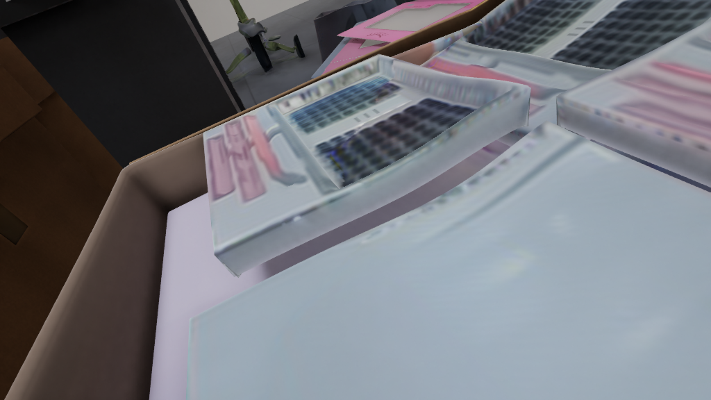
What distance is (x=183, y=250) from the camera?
216mm

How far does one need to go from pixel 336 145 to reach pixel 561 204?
0.376ft

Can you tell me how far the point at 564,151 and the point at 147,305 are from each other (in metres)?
0.215

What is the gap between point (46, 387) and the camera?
0.109 m

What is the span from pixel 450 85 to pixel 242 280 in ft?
0.496

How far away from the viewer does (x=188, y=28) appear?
1.131 ft

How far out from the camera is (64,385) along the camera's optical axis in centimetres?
11.6

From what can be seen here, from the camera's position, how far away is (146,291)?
0.624 ft

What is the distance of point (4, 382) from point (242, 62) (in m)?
2.133

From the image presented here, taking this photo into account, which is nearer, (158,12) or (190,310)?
(190,310)

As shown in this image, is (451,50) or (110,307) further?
(451,50)

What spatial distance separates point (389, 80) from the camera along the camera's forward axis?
0.787 feet

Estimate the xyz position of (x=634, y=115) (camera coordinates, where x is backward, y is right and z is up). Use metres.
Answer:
(-0.123, 0.100, 0.030)

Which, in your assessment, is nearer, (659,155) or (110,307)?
(659,155)

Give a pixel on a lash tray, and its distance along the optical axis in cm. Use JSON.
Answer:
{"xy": [285, 149], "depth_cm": 18.7}

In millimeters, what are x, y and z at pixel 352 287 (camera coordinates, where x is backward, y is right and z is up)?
(-122, -1, -31)

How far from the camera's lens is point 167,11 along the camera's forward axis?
0.332m

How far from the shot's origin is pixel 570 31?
23.9cm
